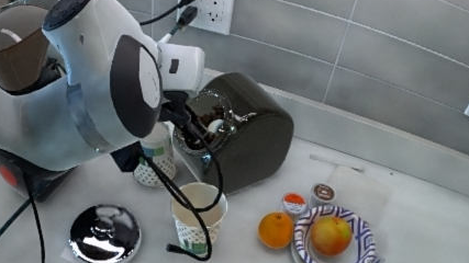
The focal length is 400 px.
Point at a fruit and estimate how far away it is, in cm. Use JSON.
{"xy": [322, 237], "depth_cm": 68.1}
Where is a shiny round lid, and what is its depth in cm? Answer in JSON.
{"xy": [110, 232], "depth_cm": 64.6}
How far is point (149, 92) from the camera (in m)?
0.379
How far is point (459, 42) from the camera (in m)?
0.652
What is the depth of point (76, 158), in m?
0.378
